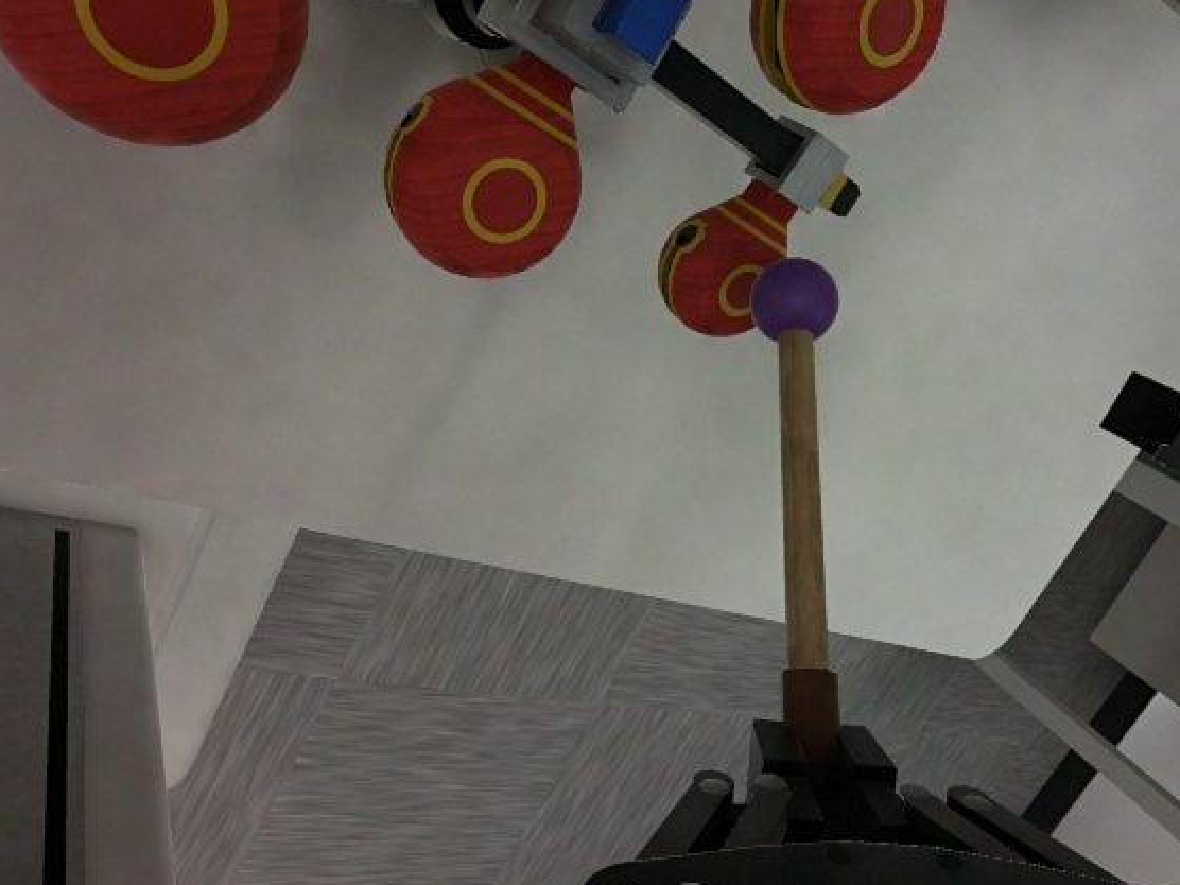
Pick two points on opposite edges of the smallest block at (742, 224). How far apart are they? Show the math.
True size: about 6.1 cm
Edge pixels: (686, 326), (800, 123)
Size in the image = sqrt((800 - 686)^2 + (326 - 123)^2) = 233 px
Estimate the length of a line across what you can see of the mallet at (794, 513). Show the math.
True size: about 10.8 cm
Edge pixels: (794, 257), (794, 736)
Size in the image = 736 - 257 = 479 px
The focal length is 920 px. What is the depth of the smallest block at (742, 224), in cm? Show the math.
Depth = focal length * true size / size in the image = 920 * 6.1 / 233 = 24.1 cm
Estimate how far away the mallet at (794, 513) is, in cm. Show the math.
Depth = focal length * true size / size in the image = 920 * 10.8 / 479 = 20.7 cm
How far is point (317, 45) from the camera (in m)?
0.296
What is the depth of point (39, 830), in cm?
47.1
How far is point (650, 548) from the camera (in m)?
0.466
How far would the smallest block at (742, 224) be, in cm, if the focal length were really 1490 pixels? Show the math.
Depth = focal length * true size / size in the image = 1490 * 6.1 / 233 = 39.0 cm
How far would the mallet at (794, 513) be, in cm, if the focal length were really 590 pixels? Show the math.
Depth = focal length * true size / size in the image = 590 * 10.8 / 479 = 13.3 cm
